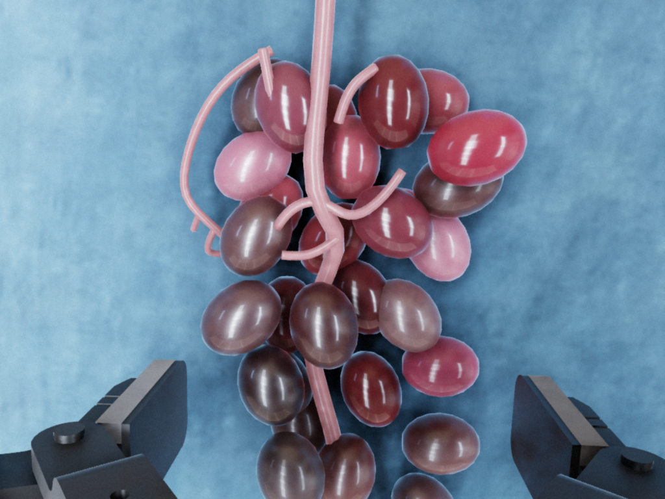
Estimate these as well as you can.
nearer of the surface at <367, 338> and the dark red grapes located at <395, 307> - the dark red grapes located at <395, 307>
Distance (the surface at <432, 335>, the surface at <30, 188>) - 12.2 cm
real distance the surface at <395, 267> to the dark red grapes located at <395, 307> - 2.2 cm
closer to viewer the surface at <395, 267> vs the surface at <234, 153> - the surface at <234, 153>
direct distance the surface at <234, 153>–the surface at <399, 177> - 4.3 cm
